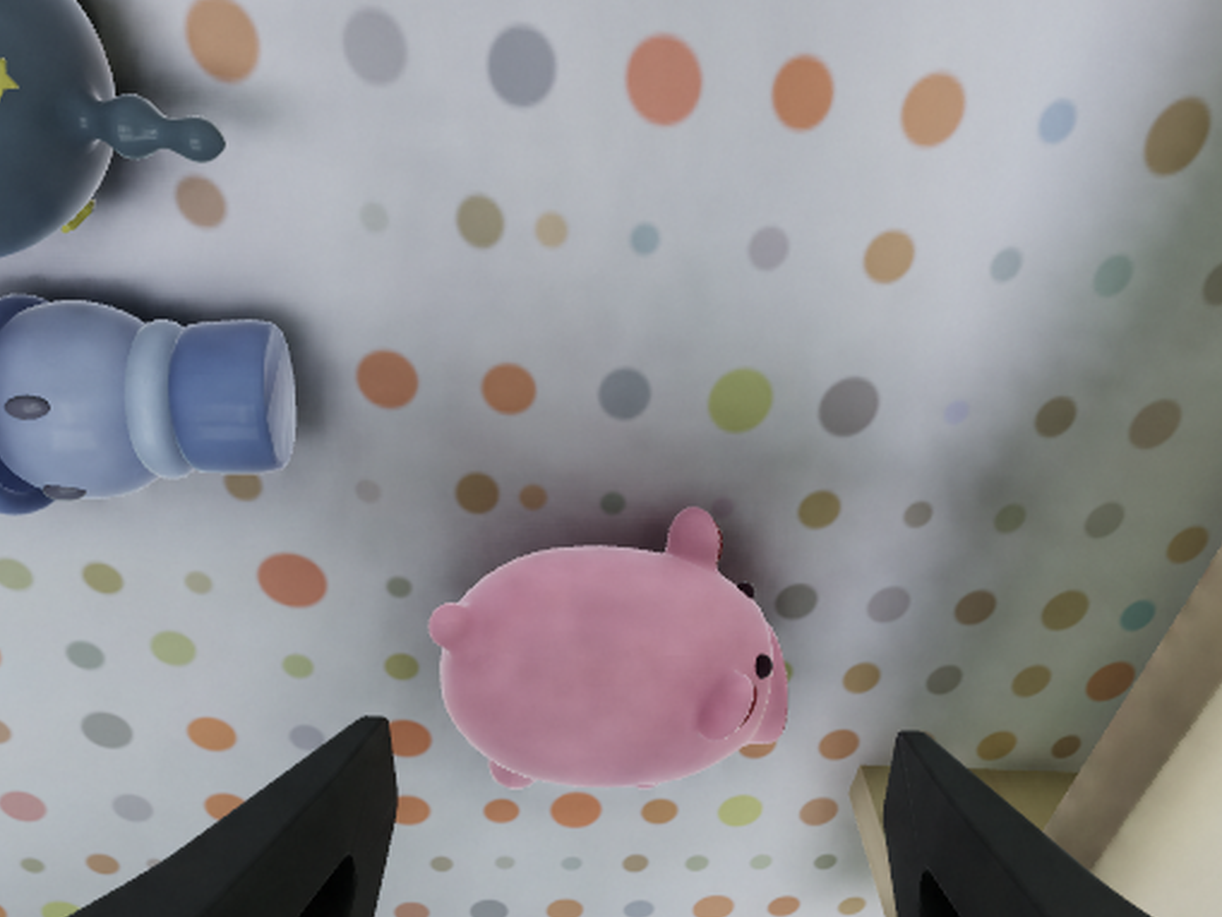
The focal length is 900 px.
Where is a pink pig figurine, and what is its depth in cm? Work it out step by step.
Location: (572, 649)
Endpoints: (448, 712), (765, 620)
Span in the image = √((765 − 448)² + (712 − 620)²) = 330 px
Actual span ≈ 4.3 cm
Depth = focal length × actual span / span in the image = 900 × 4.3 / 330 = 11.7 cm
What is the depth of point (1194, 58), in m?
0.10
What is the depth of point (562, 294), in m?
0.11
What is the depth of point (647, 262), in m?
0.11
